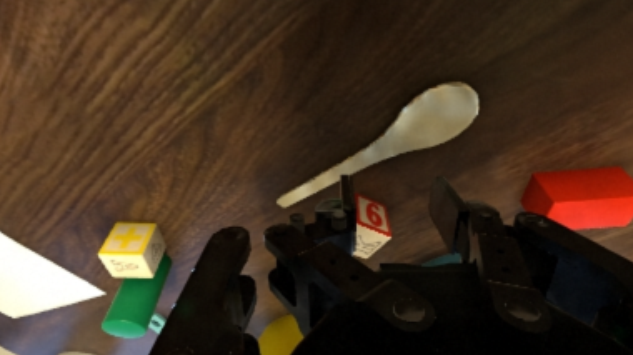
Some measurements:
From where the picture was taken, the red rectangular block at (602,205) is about 8 inches away.
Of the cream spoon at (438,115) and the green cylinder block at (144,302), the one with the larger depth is the green cylinder block.
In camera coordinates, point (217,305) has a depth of 3 inches.
